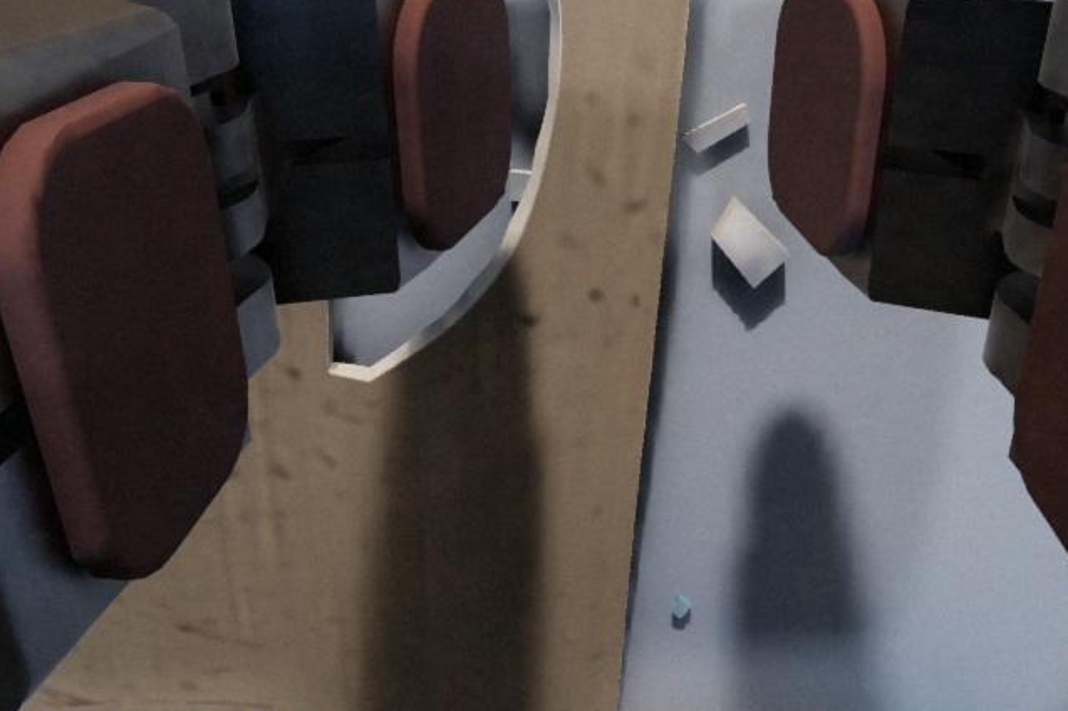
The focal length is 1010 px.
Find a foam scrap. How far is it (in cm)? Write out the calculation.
Location: (713, 126)
Edge pixels: (689, 144), (747, 112)
Apparent size = sqrt((747 - 689)^2 + (144 - 112)^2) = 66 px
Physical size: about 1.2 cm
Depth = focal length * physical size / apparent size = 1010 * 1.2 / 66 = 18.4 cm
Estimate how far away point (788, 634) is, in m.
0.23
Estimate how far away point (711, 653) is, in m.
0.23
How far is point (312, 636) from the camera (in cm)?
21.0
